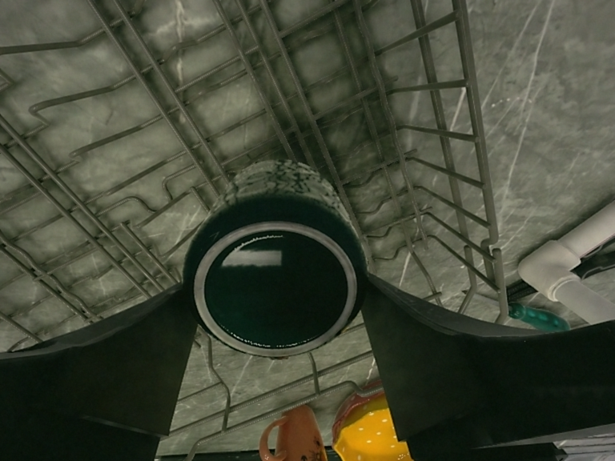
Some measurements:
Camera-to-dark green mug at pixel column 275, row 258 range in cm? Format: JSON
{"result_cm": 10.8}
Camera-to-white pvc pipe stand at pixel column 563, row 285 range in cm? Format: JSON
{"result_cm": 26.2}
Camera-to-surface at column 592, row 6 range in cm? Format: JSON
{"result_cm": 20.6}
Camera-to-wire dish rack at pixel column 459, row 10 range in cm? Format: JSON
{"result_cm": 11.6}
Camera-to-surface at column 603, row 22 range in cm? Format: JSON
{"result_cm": 21.1}
Camera-to-surface at column 249, row 448 range in cm? Format: JSON
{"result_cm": 42.4}
